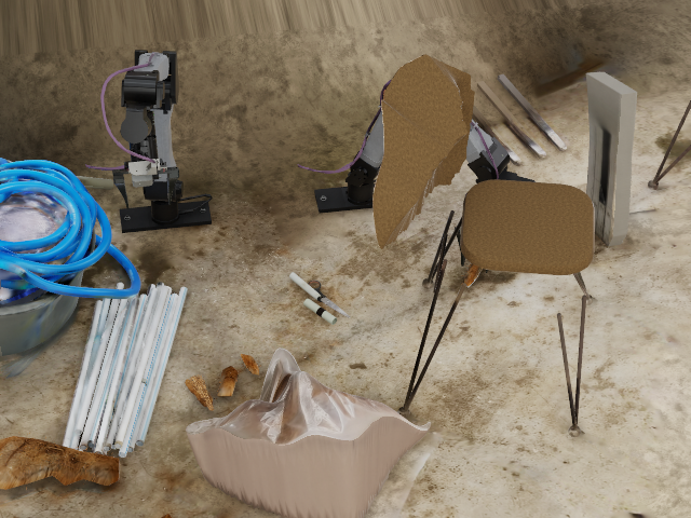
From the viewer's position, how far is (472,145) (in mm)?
4366

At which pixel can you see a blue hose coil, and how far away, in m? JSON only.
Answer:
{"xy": [64, 187], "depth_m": 4.326}

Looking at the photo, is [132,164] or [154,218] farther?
[154,218]

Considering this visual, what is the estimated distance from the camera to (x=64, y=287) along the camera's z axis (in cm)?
417.1

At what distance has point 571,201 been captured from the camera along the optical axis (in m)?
4.08

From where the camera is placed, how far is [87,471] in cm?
402.0

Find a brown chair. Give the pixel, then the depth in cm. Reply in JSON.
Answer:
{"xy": [531, 234], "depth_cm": 400.5}

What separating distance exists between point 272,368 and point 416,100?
2.110 ft

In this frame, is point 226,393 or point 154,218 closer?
point 226,393

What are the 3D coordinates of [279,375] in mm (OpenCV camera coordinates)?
(-138, 242, 4146)

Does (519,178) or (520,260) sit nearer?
(520,260)

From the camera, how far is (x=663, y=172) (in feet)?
15.38

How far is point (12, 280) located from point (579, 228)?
3.909 feet

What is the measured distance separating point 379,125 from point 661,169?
2.316 ft

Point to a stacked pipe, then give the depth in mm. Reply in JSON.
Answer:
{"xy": [159, 350], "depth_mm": 4299}

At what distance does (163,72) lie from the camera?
14.099 feet

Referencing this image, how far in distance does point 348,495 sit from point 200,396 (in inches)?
17.59

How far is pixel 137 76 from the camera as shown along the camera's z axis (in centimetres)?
412.0

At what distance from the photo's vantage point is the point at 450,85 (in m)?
4.04

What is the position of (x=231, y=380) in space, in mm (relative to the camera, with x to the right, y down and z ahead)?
(-242, 258, 4226)
